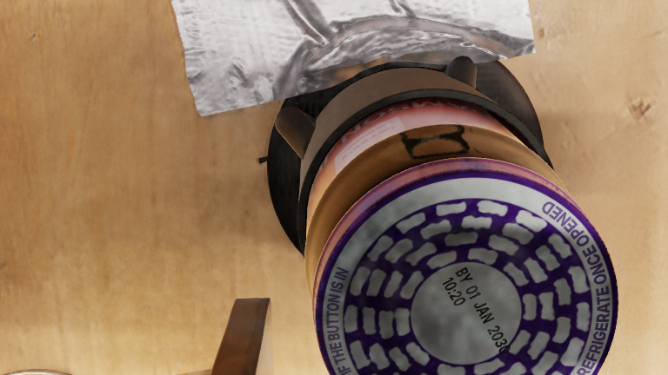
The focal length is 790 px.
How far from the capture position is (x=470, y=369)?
0.175 m

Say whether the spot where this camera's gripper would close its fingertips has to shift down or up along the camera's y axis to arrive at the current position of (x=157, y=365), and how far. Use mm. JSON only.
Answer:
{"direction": "down", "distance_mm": 45}

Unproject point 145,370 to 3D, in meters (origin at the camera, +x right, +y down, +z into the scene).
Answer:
(-0.077, 0.075, 0.324)

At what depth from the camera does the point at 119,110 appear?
0.295 meters

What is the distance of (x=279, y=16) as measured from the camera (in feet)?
0.937

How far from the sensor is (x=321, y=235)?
0.625ft

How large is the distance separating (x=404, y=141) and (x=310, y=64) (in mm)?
105

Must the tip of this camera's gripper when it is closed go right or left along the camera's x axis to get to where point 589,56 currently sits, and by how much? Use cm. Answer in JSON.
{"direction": "right", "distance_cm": 6.5}

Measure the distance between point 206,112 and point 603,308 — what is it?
17.3cm

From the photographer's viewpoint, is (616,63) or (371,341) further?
(616,63)

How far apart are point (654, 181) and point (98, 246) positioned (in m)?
0.218

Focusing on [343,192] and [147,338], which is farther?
[147,338]

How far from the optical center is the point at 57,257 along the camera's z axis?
0.310 metres

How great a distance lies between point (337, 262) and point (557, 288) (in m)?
0.048

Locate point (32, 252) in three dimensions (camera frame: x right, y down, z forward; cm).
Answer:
(-11.9, 2.5, 31.0)

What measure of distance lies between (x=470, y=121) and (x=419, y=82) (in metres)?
0.042

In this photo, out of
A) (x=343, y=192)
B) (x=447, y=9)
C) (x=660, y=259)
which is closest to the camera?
(x=343, y=192)

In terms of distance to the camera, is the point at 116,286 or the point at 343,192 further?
the point at 116,286

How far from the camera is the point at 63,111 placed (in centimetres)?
29.5

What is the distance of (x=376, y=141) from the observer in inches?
7.83

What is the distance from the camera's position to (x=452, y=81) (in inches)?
10.01

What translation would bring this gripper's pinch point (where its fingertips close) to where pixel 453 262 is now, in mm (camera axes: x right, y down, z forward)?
(-3, -12, -4)

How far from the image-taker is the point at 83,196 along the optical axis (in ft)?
0.996

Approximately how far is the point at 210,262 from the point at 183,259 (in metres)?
0.011

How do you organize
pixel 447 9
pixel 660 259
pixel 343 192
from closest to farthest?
1. pixel 343 192
2. pixel 447 9
3. pixel 660 259

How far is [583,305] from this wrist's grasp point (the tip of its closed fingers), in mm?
25

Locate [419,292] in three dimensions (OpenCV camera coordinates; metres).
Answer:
(0.019, 0.023, 0.170)
